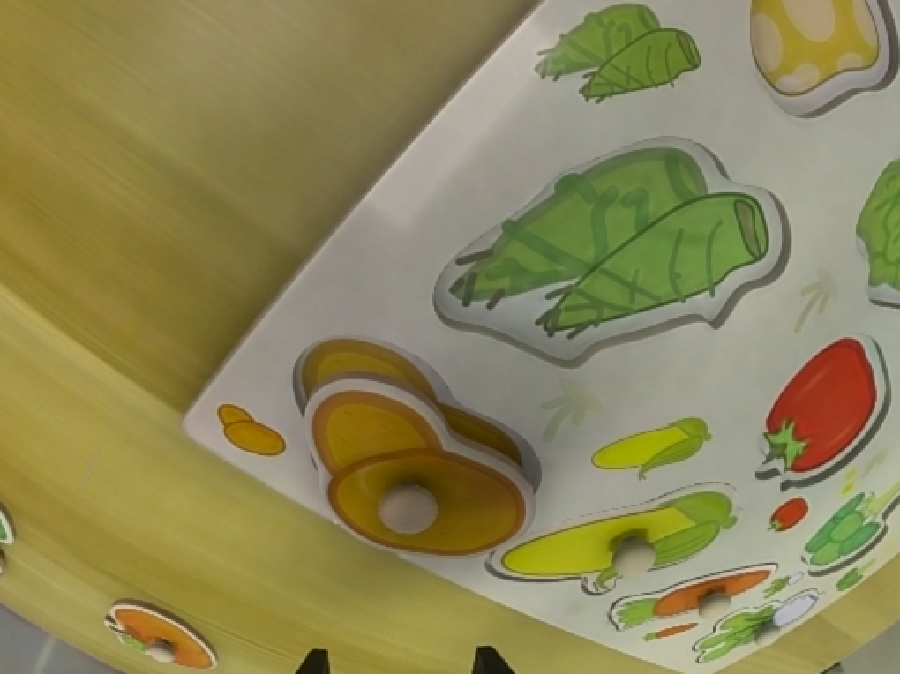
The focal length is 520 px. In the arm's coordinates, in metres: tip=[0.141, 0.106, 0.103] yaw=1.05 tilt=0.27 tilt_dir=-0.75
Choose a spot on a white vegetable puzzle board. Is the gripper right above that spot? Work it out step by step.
White vegetable puzzle board: at (722, 69)
Going straight down, the gripper lands at: (408, 510)
Gap right in the picture: about 0.055 m
Gap up in the picture: about 0.108 m
Picture right, in the arm's axes = (cos(yaw), sin(yaw)) = (cos(1.05), sin(1.05)) = (0.498, 0.867)
Picture up, in the arm's axes = (-sin(yaw), cos(yaw)) = (-0.867, 0.498)
Move = gap right * picture right + gap up * picture up = 0.055 * (0.498, 0.867) + 0.108 * (-0.867, 0.498) = (-0.066, 0.101) m
New position = tip + move = (0.141, 0.106) + (-0.066, 0.101) = (0.075, 0.207) m
Distance to move = sqrt((-0.066)^2 + 0.101^2) = 0.121 m
Lined up (within 0.02 m)? 0.121 >= 0.02, so no
